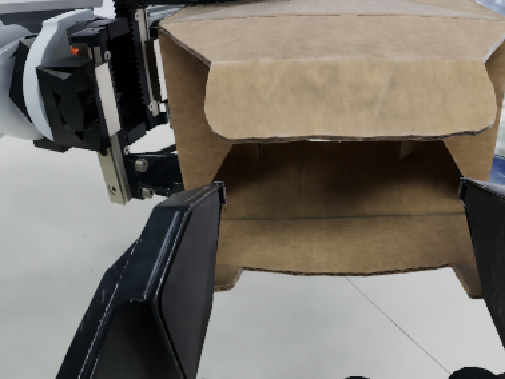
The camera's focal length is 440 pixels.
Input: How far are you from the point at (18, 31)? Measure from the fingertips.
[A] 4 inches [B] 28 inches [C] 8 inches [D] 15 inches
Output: C
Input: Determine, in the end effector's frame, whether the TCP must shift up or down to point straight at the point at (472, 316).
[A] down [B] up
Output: A
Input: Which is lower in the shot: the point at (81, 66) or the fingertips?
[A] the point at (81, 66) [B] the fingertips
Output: B
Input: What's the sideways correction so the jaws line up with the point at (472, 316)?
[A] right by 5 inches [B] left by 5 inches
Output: A
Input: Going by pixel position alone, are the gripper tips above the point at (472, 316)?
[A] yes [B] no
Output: A
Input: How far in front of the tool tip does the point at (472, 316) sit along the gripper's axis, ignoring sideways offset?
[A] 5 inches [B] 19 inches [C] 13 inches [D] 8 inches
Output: A
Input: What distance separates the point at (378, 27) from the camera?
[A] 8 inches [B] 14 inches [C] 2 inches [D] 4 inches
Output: D
